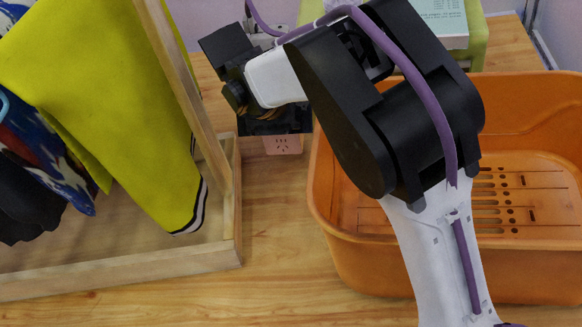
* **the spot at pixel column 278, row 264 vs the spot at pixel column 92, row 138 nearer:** The spot at pixel column 92, row 138.
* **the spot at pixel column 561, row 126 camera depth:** 71.8 cm.
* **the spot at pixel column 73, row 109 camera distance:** 48.1 cm.
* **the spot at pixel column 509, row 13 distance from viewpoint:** 105.8 cm.
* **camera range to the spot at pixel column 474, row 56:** 75.2 cm.
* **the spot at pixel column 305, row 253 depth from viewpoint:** 74.2 cm.
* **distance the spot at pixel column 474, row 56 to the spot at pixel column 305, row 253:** 38.4 cm.
